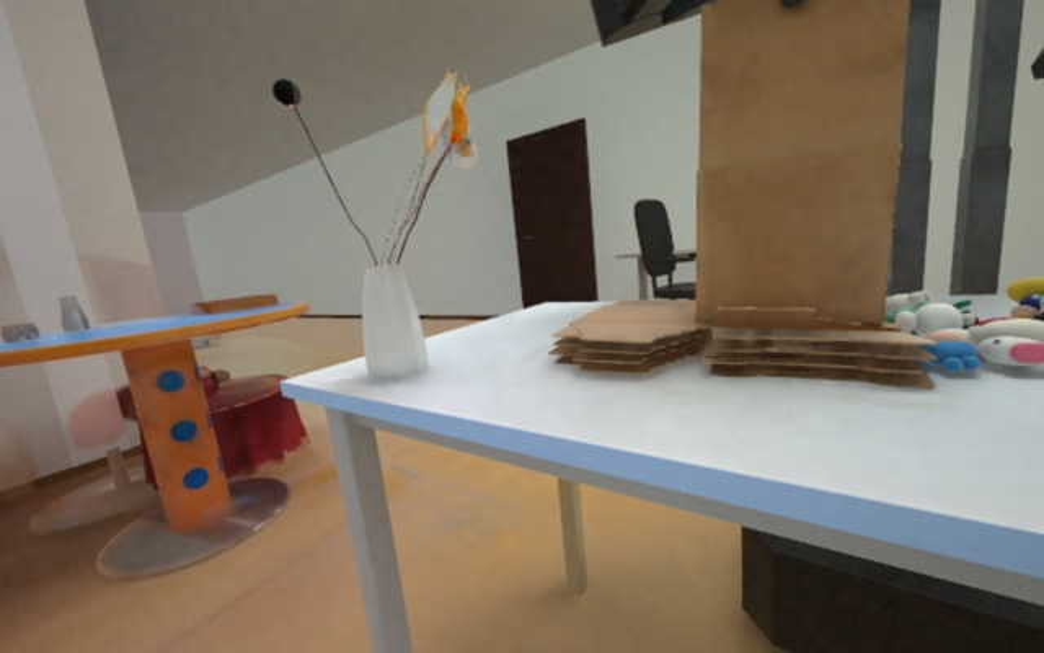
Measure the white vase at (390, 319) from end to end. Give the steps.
Actual span: about 12.1 cm
Endpoints: (383, 264), (399, 378)
Span in the image = sqrt((399 - 383)^2 + (378 - 264)^2) = 115 px
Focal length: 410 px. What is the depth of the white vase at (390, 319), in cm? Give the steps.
Distance = focal length * actual span / span in the image = 410 * 12.1 / 115 = 43.1 cm
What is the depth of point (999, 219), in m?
0.699
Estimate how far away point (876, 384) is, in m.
0.295
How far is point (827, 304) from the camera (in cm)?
38.4
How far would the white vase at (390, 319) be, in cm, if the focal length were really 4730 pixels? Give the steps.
Distance = focal length * actual span / span in the image = 4730 * 12.1 / 115 = 497.7 cm
